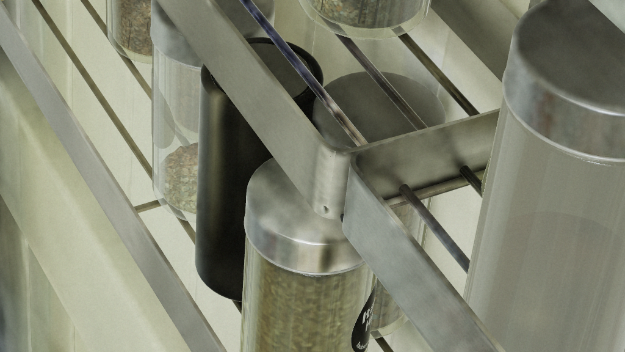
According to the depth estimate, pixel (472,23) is 51 cm from the camera.
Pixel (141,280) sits 87 cm from the camera.
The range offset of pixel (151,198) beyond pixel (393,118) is 32 cm.
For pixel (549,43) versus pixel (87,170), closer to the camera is pixel (549,43).
